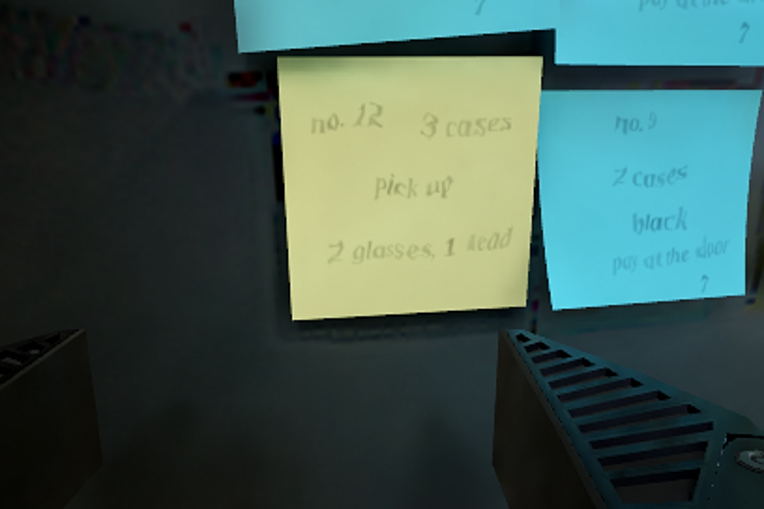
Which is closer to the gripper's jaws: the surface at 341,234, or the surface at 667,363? The surface at 341,234
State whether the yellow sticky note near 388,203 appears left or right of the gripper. Right
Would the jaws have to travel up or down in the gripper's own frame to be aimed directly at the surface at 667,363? Down
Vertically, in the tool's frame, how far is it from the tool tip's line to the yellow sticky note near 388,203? 1.0 in up
